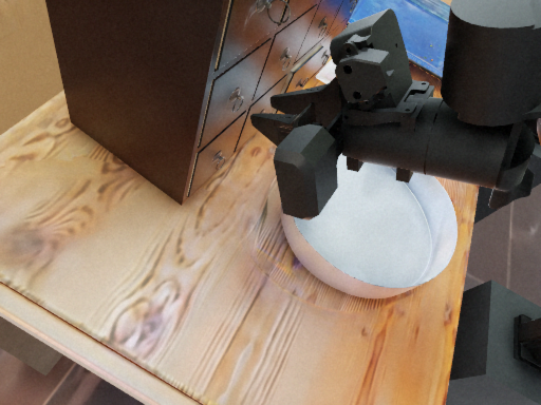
**Camera-to-spot at pixel [84, 15] range?**
31.9 cm

**Check whether the spot at pixel [454, 150] lies at a greater depth than the spot at pixel [162, 130]. Reply YES or NO.**
NO

**Estimate how far from the lens the spot at pixel [243, 11] is.**
26.7 cm

**Along the viewing direction, how far away is the spot at pixel [368, 87]?**
23.7 cm

**Depth of the spot at pixel [174, 181] from the viewer?**
42.4 cm

**What's the camera's distance to the spot at pixel [372, 96]?**
24.0 cm

